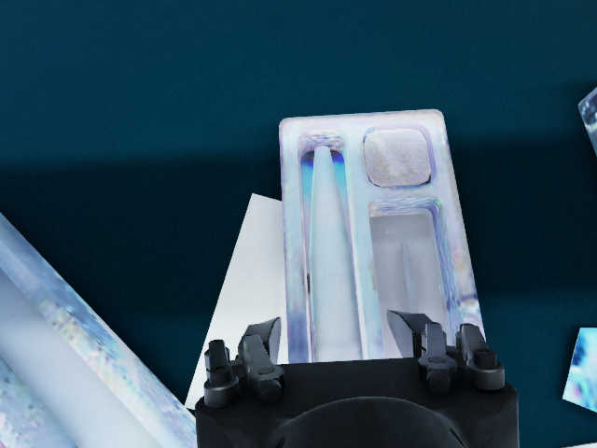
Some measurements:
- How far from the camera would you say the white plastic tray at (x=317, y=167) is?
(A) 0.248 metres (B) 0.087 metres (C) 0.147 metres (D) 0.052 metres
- (A) 0.248 metres
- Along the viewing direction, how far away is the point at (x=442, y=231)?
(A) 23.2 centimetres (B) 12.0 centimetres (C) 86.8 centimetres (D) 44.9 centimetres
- (A) 23.2 centimetres
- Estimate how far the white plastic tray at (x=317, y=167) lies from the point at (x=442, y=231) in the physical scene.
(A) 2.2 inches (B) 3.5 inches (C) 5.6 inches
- (B) 3.5 inches
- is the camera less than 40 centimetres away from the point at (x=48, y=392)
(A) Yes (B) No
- (A) Yes
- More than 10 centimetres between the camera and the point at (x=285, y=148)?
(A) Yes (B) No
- (A) Yes
